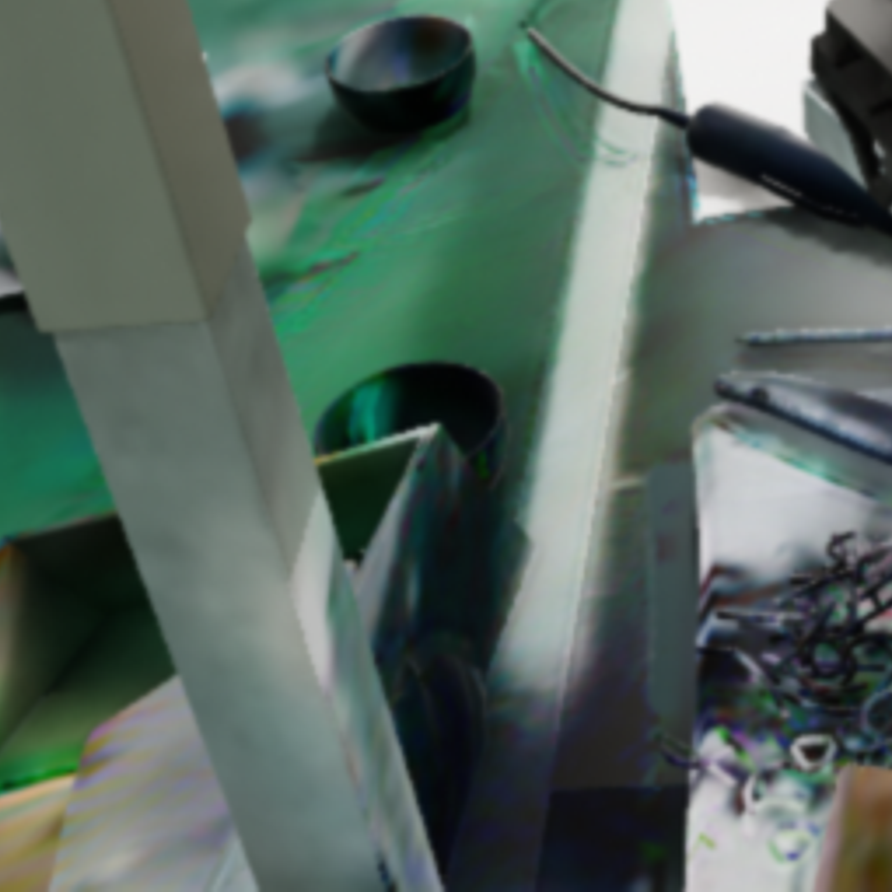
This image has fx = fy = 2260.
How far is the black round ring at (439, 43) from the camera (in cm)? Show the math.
Real size ≈ 9.2 cm
Edge pixels: (325, 73), (475, 73)
Size in pixels = 475 − 325 = 150 px
Depth = focal length × real size / size in pixels = 2260 × 9.2 / 150 = 138.6 cm
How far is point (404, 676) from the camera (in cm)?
86.4
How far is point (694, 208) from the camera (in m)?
1.200
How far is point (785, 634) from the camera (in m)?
0.868
